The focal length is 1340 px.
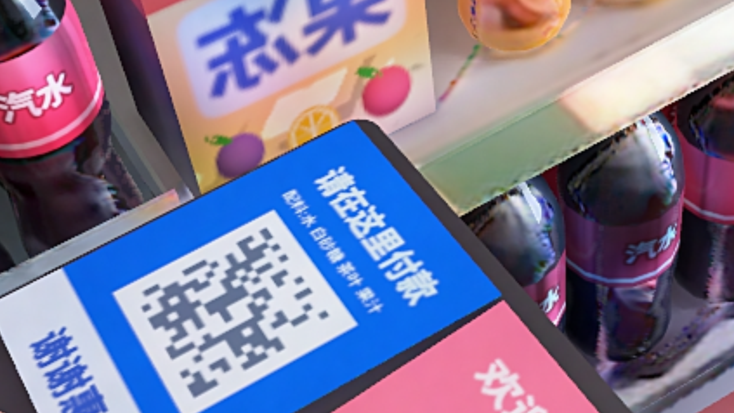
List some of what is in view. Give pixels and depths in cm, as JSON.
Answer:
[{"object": "blue qr code sign", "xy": [146, 368], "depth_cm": 54.2}]

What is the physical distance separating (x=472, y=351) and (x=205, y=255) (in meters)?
0.129

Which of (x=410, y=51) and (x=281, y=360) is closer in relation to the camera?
(x=281, y=360)

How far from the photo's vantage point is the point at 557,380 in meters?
0.510

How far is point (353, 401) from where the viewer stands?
51.7 centimetres

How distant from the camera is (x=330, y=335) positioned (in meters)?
0.540

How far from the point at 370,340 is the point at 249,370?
0.164ft

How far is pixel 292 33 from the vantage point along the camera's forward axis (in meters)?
0.825

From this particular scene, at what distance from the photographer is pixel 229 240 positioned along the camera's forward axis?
58.2 cm

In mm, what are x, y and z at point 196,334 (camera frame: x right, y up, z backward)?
(-70, -52, -550)

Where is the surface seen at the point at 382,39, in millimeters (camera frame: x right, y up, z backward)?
(10, 109, -868)

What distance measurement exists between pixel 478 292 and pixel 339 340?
0.060 metres

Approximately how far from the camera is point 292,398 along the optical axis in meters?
0.522

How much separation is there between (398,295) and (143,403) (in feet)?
0.364

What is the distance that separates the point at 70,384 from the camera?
0.542m

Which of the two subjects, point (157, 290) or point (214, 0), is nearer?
point (157, 290)

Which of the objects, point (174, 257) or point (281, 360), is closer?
point (281, 360)

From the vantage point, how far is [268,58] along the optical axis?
32.60 inches
